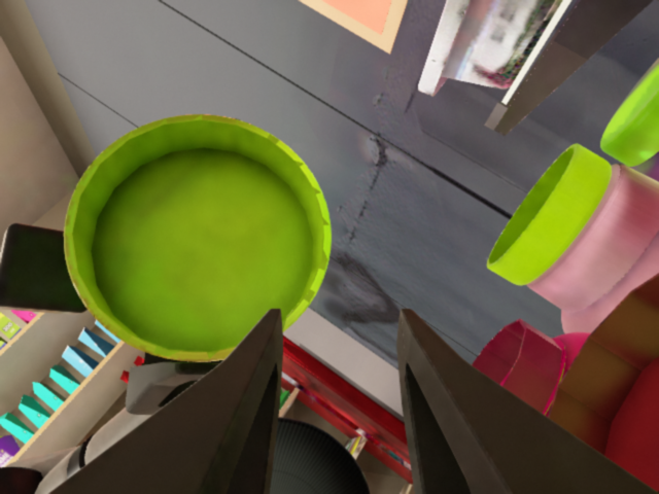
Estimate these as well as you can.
1. the depth at point x=277, y=22? (in mm) Tell me briefly.
About 803 millimeters from the camera.
2. As seen in the photo, which lies farther from the camera: point x=522, y=259 or point x=522, y=447? Tell me briefly.
Point x=522, y=259 is the more distant one.
3. Camera-to-point x=569, y=376 range? (in mm) Tell me briefly.
Maybe 160 millimeters.
4. camera to point x=369, y=236 distance pls
(in mm) Tell me briefly.
It's 1135 millimeters away.
5. How far back from the lens is point x=573, y=66? (in mm) Tell me briefly.
Approximately 390 millimeters.
